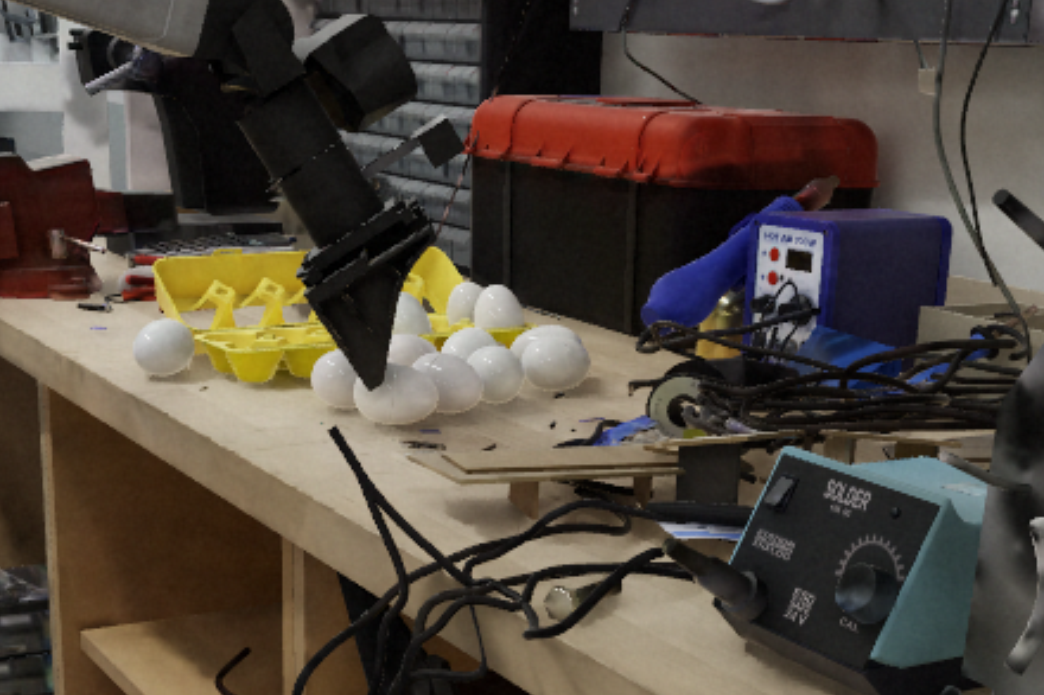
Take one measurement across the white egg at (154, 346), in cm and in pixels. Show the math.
Real size ≈ 5.0 cm
Edge pixels: (133, 346), (194, 346)
Size in the image = 194 - 133 = 61 px
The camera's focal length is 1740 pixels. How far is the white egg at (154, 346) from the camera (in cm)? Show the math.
Distance from the camera = focal length · real size / size in the image = 1740 · 5.0 / 61 = 142.6 cm
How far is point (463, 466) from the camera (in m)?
1.016
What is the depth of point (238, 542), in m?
1.825
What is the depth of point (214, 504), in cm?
179.9
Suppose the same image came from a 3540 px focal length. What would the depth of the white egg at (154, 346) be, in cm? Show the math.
Distance from the camera = focal length · real size / size in the image = 3540 · 5.0 / 61 = 290.2 cm
